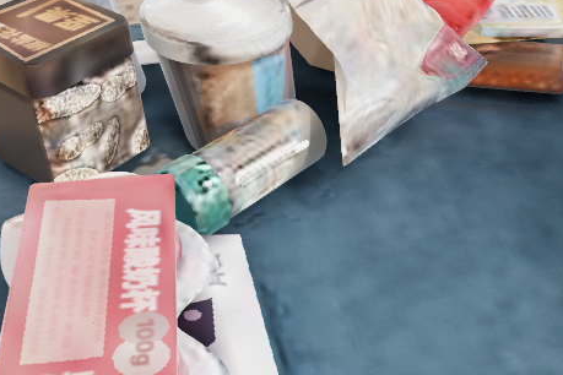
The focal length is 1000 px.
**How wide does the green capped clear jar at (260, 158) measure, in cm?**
approximately 3.7cm

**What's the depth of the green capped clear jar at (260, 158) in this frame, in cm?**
approximately 49.7cm

